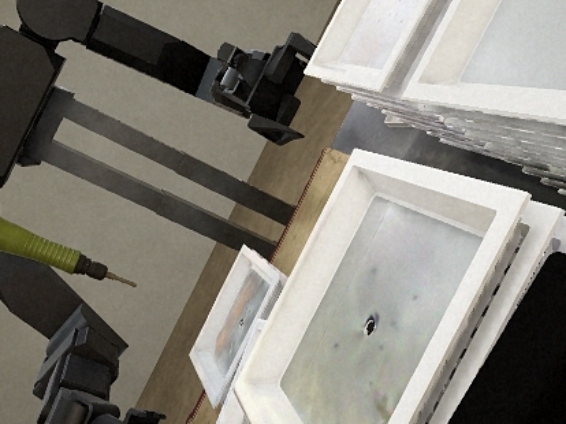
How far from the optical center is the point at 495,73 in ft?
1.294

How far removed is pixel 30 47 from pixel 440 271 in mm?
974

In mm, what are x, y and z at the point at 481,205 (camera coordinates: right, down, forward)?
(96, -3, 318)

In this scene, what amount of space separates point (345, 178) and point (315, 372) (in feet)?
0.450

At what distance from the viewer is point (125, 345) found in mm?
1089

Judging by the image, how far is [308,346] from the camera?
1.504 ft

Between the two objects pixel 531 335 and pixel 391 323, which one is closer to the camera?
pixel 531 335

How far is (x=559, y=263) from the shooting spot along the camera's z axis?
0.703 feet

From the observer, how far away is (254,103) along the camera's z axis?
3.048 ft

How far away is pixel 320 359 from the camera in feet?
1.430

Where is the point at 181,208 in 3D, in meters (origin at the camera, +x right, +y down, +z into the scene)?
(-0.213, -0.007, 1.379)

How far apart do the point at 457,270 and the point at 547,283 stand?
0.437ft

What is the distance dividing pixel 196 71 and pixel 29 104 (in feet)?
1.045

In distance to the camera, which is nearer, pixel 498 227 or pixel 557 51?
pixel 498 227

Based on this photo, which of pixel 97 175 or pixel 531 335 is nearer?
pixel 531 335

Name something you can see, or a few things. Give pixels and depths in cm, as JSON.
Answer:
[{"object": "green power screwdriver", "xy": [6, 233], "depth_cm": 84.1}]

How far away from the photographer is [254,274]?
1025 mm

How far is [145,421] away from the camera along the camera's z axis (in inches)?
29.85
